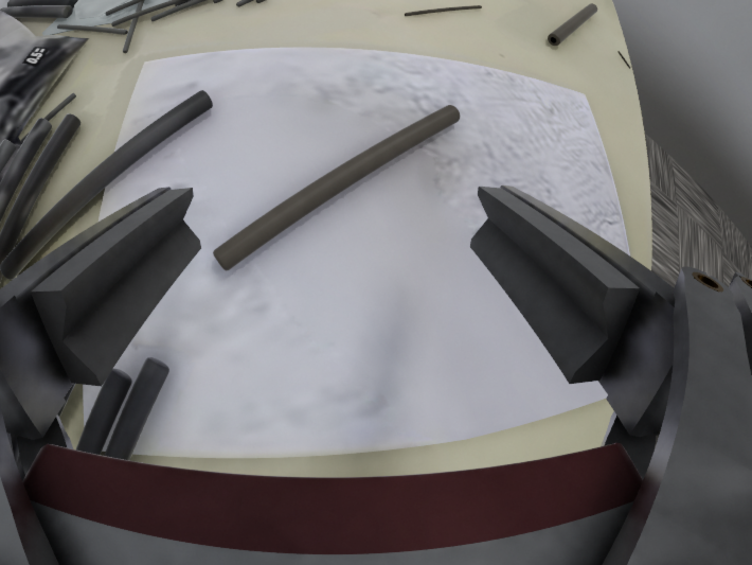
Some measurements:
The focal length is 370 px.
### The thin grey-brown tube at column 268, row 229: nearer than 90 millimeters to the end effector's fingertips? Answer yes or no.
yes

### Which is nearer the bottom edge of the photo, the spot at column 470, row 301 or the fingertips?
The spot at column 470, row 301 is closer to the bottom edge than the fingertips.

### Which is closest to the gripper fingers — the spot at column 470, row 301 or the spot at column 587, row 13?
The spot at column 470, row 301 is the closer one.

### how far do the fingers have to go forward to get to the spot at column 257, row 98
About 76 millimeters.

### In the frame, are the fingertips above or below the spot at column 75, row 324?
The fingertips appear above the spot at column 75, row 324 in the frame.

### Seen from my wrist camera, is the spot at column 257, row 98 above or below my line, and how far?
Moving 36 millimeters up aligns it.

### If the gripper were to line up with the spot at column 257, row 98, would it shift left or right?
Left, as far as I can tell.

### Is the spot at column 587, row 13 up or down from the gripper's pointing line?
You'd move up.

